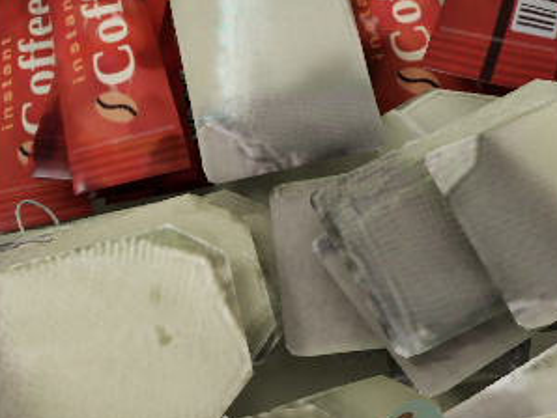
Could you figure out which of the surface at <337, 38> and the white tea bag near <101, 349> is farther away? surface at <337, 38>
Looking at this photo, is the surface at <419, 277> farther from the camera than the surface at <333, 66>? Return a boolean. False
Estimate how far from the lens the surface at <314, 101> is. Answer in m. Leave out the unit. 0.211
